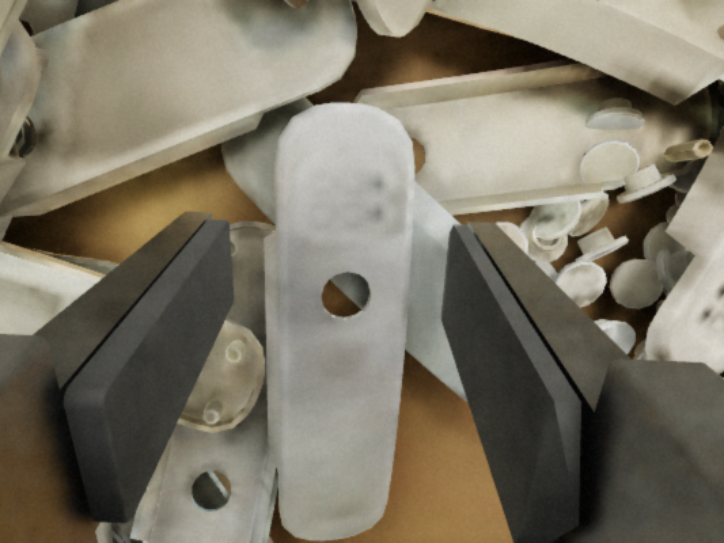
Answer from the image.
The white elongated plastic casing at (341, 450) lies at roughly 98 millimetres from the camera.
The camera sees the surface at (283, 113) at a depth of 98 millimetres.
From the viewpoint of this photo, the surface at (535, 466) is 40 millimetres away.
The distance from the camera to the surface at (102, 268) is 113 millimetres.
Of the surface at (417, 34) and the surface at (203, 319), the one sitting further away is the surface at (417, 34).
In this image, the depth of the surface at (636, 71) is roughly 88 millimetres.
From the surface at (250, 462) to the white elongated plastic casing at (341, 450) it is 27 millimetres.
